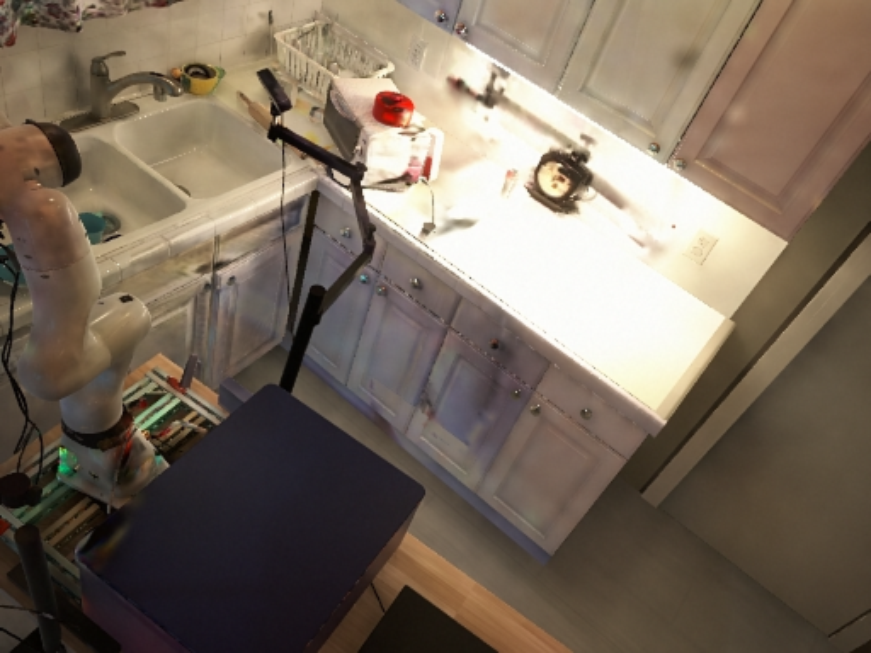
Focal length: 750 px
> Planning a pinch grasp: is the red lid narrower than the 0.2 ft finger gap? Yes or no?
No
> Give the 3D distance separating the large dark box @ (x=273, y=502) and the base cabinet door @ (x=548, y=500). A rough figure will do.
Around 4 ft
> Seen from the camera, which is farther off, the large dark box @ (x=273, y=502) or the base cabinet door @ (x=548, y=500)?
The base cabinet door
